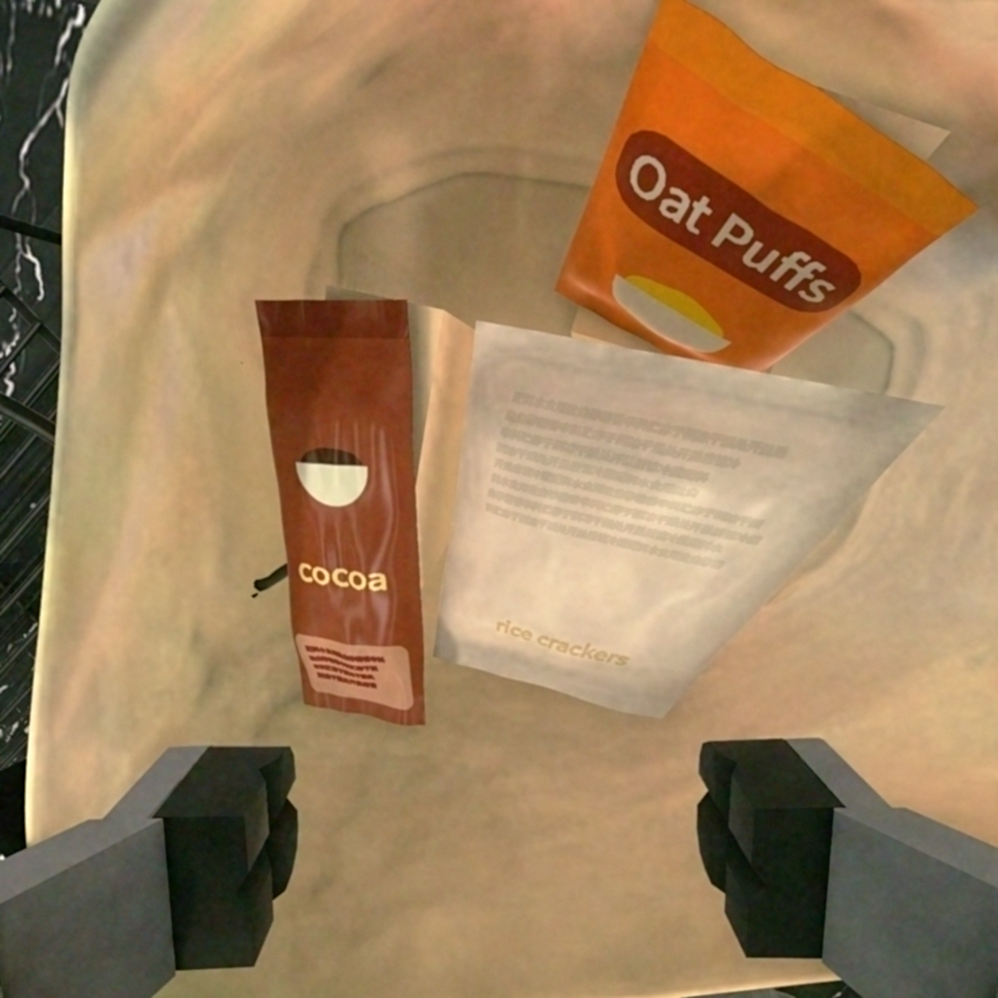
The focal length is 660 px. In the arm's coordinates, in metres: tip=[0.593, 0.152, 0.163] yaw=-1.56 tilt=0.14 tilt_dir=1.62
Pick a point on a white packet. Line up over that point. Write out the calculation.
White packet: pixel (597, 525)
Going straight down, the gripper lands at: (538, 584)
Offset right in the picture ~ 0.015 m
Offset up in the picture ~ 0.018 m
Picture right, in the arm's axes = (cos(yaw), sin(yaw)) = (cos(-1.56), sin(-1.56)) = (0.011, -1.000)
Picture up, in the arm's axes = (-sin(yaw), cos(yaw)) = (1.000, 0.011)
Move = offset right * picture right + offset up * picture up = 0.015 * (0.011, -1.000) + 0.018 * (1.000, 0.011) = (0.018, -0.015) m
Target = tip + move = (0.593, 0.152) + (0.018, -0.015) = (0.611, 0.137) m
Length of the move = sqrt(0.018**2 + (-0.015)**2) = 0.023 m
Lined up already (within 0.02 m)? 0.023 >= 0.02, so no
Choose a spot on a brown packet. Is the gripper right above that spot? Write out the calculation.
Brown packet: pixel (337, 501)
Going straight down, the gripper lands at: (538, 584)
Offset right in the picture ~ -0.056 m
Offset up in the picture ~ 0.023 m
Picture right, in the arm's axes = (cos(yaw), sin(yaw)) = (cos(-1.56), sin(-1.56)) = (0.011, -1.000)
Picture up, in the arm's axes = (-sin(yaw), cos(yaw)) = (1.000, 0.011)
Move = offset right * picture right + offset up * picture up = -0.056 * (0.011, -1.000) + 0.023 * (1.000, 0.011) = (0.022, 0.056) m
Target = tip + move = (0.593, 0.152) + (0.022, 0.056) = (0.615, 0.208) m
Length of the move = sqrt(0.022**2 + 0.056**2) = 0.060 m
Lined up (within 0.02 m)? 0.060 >= 0.02, so no
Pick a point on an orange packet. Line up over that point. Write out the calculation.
Orange packet: pixel (789, 181)
Going straight down, the gripper lands at: (538, 584)
Offset right in the picture ~ 0.071 m
Offset up in the picture ~ 0.114 m
Picture right, in the arm's axes = (cos(yaw), sin(yaw)) = (cos(-1.56), sin(-1.56)) = (0.011, -1.000)
Picture up, in the arm's axes = (-sin(yaw), cos(yaw)) = (1.000, 0.011)
Move = offset right * picture right + offset up * picture up = 0.071 * (0.011, -1.000) + 0.114 * (1.000, 0.011) = (0.115, -0.070) m
Target = tip + move = (0.593, 0.152) + (0.115, -0.070) = (0.708, 0.082) m
Length of the move = sqrt(0.115**2 + (-0.070)**2) = 0.135 m
Lined up already (within 0.02 m)? 0.135 >= 0.02, so no
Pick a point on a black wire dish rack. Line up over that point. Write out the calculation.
Black wire dish rack: pixel (41, 422)
Going straight down, the gripper lands at: (538, 584)
Offset right in the picture ~ -0.153 m
Offset up in the picture ~ 0.044 m
Picture right, in the arm's axes = (cos(yaw), sin(yaw)) = (cos(-1.56), sin(-1.56)) = (0.011, -1.000)
Picture up, in the arm's axes = (-sin(yaw), cos(yaw)) = (1.000, 0.011)
Move = offset right * picture right + offset up * picture up = -0.153 * (0.011, -1.000) + 0.044 * (1.000, 0.011) = (0.042, 0.153) m
Target = tip + move = (0.593, 0.152) + (0.042, 0.153) = (0.635, 0.305) m
Length of the move = sqrt(0.042**2 + 0.153**2) = 0.159 m
Lined up already (within 0.02 m)? 0.159 >= 0.02, so no
